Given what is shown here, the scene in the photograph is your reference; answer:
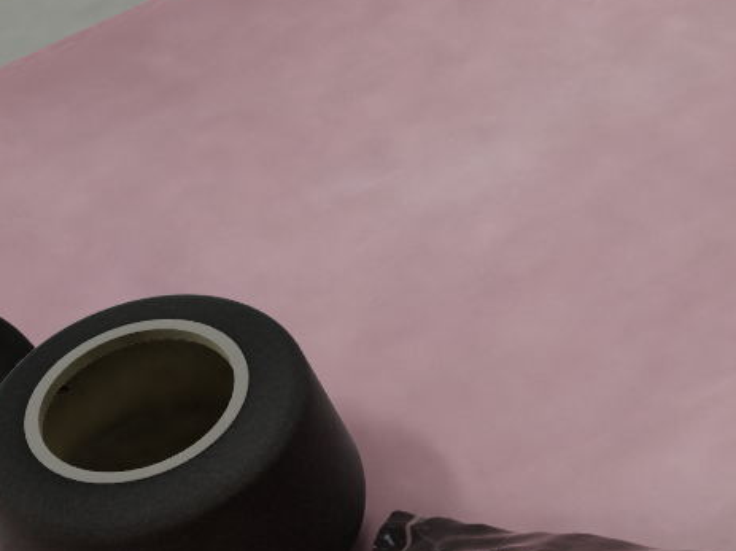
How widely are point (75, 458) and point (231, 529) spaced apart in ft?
0.310

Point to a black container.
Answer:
[158, 539]

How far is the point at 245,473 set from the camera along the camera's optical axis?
0.593 metres

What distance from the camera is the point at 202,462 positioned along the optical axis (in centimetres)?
59.6

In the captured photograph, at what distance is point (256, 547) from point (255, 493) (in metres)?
0.014

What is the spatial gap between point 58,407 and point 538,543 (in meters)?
0.142

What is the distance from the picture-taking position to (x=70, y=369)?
0.634 m

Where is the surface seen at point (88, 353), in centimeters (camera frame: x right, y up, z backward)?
(-7.2, -2.0, -63.6)

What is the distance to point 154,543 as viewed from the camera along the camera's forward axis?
0.589 m

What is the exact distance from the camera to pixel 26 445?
2.014 ft

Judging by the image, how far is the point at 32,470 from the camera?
0.607 metres

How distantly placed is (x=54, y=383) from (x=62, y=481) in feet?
0.121

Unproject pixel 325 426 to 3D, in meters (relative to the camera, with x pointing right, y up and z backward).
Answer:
(-0.011, -0.038, -0.619)

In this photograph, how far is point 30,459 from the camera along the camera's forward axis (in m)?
0.610

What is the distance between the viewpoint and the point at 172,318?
639mm
